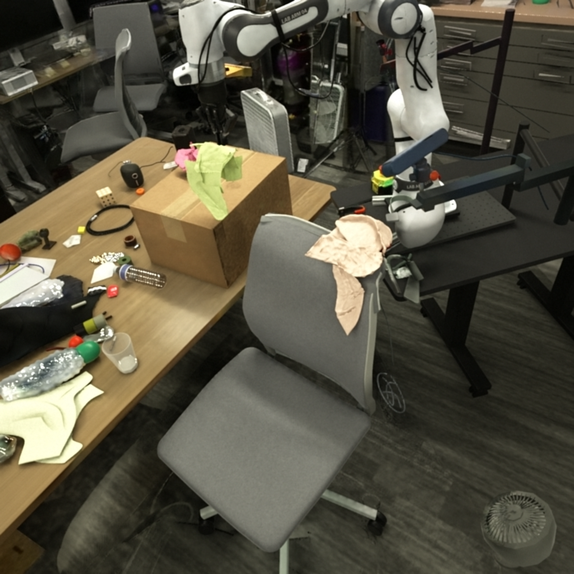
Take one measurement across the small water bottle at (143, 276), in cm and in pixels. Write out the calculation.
Physical size ≈ 19.5 cm
Opposite edges: (116, 269), (166, 282)
Apparent size = sqrt((166 - 116)^2 + (282 - 269)^2) = 52 px
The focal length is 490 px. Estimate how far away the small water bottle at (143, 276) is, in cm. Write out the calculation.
Depth = focal length * physical size / apparent size = 490 * 19.5 / 52 = 183.8 cm
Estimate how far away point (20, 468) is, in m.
1.289
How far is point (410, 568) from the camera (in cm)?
166.0
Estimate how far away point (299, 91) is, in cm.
128.2
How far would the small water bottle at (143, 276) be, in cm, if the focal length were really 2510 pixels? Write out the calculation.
Depth = focal length * physical size / apparent size = 2510 * 19.5 / 52 = 941.2 cm
